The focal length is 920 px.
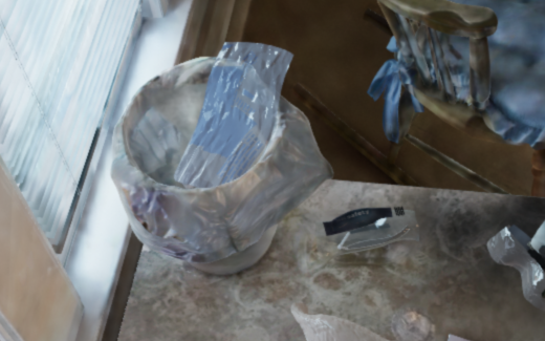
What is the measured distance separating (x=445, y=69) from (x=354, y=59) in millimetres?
717

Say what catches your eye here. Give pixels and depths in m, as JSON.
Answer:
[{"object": "wooden chair", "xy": [424, 8], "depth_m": 1.504}, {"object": "plastic package", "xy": [388, 229], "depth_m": 1.348}, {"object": "rubbish can", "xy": [149, 121], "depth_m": 1.276}, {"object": "plastic packaging", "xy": [237, 82], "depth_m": 1.206}]

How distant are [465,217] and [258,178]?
0.399 metres

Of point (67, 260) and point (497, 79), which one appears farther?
point (497, 79)

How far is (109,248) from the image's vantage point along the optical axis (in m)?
1.484

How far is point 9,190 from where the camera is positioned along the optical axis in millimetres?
1144

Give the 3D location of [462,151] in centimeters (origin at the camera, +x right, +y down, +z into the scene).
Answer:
(43.8, -4.3, 214.9)

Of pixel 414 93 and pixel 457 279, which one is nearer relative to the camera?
pixel 457 279

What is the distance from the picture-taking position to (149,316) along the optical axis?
1.353 metres

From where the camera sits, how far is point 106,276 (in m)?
1.454

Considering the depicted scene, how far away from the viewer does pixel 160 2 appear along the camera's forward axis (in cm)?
174.0

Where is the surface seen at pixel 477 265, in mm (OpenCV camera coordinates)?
(298, 139, 1355)

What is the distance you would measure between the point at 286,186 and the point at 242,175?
0.262ft

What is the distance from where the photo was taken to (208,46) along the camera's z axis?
2.239 m

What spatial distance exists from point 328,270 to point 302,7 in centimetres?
123.9

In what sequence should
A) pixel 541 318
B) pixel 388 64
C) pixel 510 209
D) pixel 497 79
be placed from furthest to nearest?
pixel 388 64 > pixel 497 79 > pixel 510 209 > pixel 541 318

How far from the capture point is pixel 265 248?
136.6 cm

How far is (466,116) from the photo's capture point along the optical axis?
169.6 centimetres
